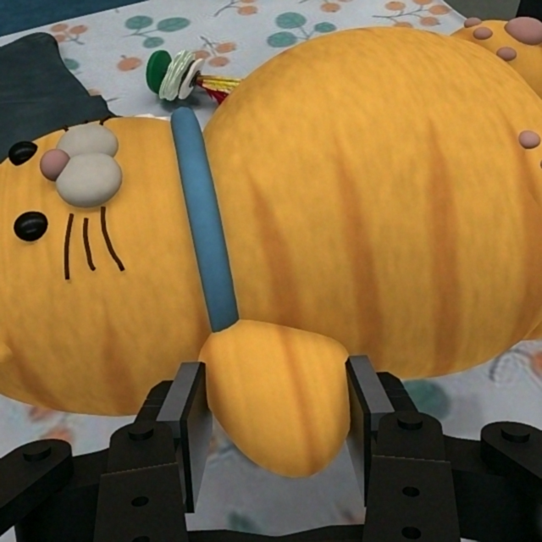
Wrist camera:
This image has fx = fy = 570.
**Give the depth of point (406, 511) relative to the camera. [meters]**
0.077 m

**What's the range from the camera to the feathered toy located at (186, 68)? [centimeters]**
48.7 cm

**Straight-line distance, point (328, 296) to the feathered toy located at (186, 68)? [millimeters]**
400 mm

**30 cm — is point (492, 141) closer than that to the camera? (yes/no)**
yes

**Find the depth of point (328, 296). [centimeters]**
14.2 cm

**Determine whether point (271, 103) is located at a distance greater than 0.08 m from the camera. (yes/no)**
yes

